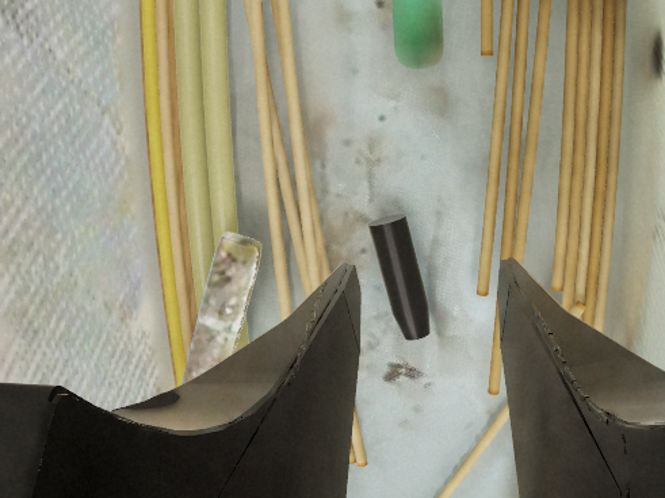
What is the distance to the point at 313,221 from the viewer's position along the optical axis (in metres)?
0.19

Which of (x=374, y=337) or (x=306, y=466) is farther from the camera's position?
(x=374, y=337)

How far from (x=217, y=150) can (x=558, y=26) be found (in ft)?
0.32

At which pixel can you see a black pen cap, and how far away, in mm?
[400, 260], 186 mm

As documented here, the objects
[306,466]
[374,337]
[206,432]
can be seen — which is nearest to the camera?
[206,432]

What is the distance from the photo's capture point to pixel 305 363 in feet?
0.33

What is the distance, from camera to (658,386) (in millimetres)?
74

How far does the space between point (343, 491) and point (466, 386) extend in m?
0.09

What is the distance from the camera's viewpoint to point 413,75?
18.6 centimetres

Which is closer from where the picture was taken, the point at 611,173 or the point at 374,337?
the point at 611,173

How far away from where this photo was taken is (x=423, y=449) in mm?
213

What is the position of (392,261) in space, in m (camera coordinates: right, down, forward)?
(0.016, 0.003, 0.187)

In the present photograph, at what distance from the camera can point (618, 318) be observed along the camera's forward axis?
196 millimetres

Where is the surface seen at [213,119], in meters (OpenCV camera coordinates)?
(-0.032, -0.034, 0.186)

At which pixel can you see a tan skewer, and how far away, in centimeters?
(294, 214), 19.5 centimeters

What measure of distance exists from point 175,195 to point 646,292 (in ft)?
0.42

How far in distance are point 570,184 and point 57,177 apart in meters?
0.13

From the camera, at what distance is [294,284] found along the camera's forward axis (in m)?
0.20

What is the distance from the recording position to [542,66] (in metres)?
0.18
